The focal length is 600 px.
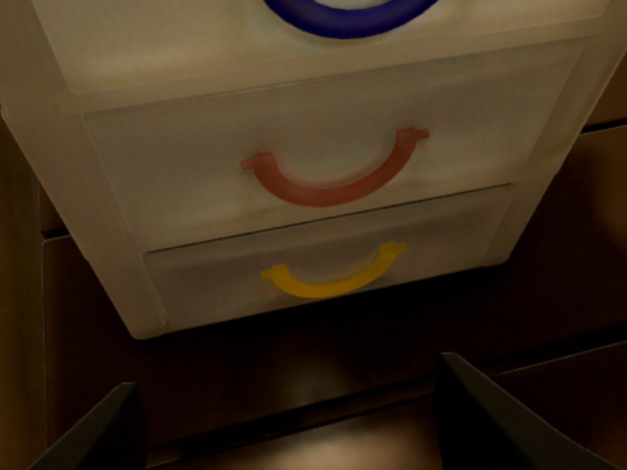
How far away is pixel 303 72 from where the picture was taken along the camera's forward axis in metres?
0.116

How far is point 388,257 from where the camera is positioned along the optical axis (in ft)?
0.582

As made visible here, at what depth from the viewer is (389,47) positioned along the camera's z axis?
0.116 m

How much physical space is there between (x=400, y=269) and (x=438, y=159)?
2.06 inches

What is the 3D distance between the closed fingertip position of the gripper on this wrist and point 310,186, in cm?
5.5

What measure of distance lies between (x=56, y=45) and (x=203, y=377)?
117 mm

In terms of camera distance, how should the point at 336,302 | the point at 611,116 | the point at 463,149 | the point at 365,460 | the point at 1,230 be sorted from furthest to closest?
the point at 1,230 > the point at 611,116 > the point at 336,302 > the point at 365,460 > the point at 463,149

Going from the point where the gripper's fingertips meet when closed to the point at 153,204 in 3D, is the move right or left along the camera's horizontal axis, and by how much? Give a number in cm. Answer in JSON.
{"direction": "left", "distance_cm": 3.2}

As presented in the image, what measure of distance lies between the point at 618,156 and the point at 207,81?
190 mm

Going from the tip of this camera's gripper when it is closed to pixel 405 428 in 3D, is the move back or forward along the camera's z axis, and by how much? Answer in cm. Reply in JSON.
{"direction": "forward", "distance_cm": 6.9}

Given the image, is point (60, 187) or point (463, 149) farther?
point (463, 149)

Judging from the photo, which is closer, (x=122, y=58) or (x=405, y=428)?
(x=122, y=58)

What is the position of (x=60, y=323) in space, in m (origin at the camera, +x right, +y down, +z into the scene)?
(-0.082, 0.029, 0.196)

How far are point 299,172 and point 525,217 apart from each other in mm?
82

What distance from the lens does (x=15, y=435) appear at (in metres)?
0.517

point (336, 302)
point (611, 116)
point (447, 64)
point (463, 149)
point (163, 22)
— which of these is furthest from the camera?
point (611, 116)

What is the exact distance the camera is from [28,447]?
1.715ft

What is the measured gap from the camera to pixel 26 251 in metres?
0.678

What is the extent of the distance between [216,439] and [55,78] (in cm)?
11.8

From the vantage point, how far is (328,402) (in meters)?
0.183

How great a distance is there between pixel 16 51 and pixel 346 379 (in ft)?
0.428

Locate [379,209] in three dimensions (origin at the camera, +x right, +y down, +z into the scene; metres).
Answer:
(0.018, -0.007, 0.163)

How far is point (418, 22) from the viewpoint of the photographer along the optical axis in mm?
112

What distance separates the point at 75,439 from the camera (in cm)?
8.5

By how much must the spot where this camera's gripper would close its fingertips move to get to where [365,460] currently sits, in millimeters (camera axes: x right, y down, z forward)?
(19, 36, 64)

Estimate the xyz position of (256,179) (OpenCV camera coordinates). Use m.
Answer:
(-0.013, -0.013, 0.138)

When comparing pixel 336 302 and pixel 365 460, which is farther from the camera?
pixel 336 302
